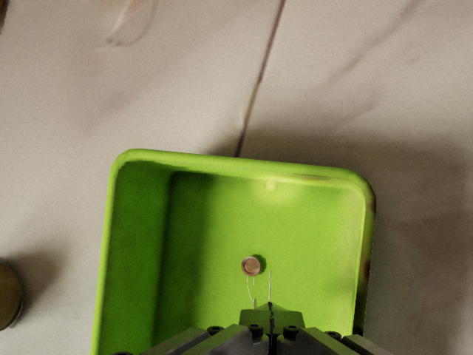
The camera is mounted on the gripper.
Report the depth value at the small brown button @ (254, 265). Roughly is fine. Looking through the camera, the small brown button @ (254, 265) is about 26 centimetres away.
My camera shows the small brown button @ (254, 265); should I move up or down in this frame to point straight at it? In image space, the end effector points at the small brown button @ (254, 265) after moving up.
